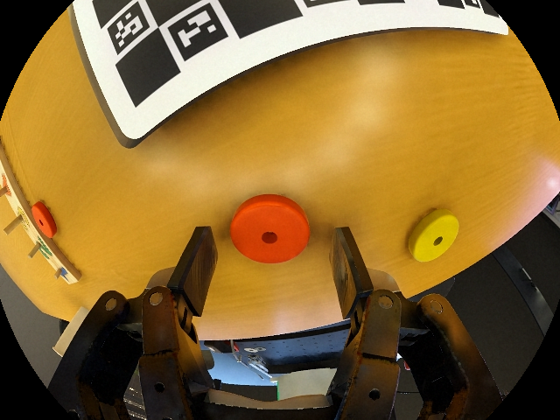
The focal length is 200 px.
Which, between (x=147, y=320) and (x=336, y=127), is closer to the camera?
(x=147, y=320)

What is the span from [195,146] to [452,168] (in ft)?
0.434

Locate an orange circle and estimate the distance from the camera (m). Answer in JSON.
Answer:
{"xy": [265, 222], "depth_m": 0.088}

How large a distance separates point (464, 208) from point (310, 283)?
4.71 inches

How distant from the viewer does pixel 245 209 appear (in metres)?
0.085

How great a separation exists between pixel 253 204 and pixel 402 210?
3.11 inches

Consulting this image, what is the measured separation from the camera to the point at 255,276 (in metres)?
0.124

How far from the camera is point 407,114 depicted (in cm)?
7.0

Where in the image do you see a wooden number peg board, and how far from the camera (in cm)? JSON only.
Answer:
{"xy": [68, 271], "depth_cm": 12.6}

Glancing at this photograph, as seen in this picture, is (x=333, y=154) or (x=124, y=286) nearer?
(x=333, y=154)

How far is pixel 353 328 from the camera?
63mm

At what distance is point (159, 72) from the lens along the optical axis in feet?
0.147

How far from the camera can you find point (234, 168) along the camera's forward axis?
85 mm

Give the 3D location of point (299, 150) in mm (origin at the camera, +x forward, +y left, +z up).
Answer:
(81, -8, 24)

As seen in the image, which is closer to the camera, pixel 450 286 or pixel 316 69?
pixel 316 69

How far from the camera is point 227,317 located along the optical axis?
158mm

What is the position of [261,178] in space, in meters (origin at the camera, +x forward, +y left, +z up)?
(0.088, 0.008, 0.014)

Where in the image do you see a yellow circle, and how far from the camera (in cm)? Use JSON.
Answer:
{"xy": [422, 248], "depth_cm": 10.0}

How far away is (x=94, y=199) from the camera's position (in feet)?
0.302

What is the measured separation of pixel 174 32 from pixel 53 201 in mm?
172
